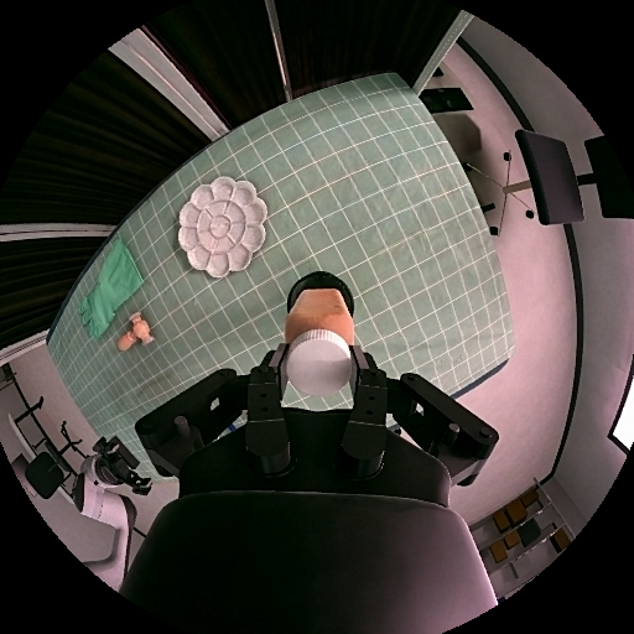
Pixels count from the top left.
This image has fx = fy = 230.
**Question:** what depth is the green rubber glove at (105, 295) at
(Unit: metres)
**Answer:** 0.395 m, roughly.

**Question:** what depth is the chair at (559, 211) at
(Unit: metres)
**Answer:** 0.525 m, roughly.

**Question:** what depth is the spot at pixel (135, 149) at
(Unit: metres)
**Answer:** 0.344 m, roughly.

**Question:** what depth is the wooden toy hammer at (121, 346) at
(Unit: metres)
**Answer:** 0.408 m, roughly.

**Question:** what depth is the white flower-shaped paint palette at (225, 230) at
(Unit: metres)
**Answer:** 0.373 m, roughly.

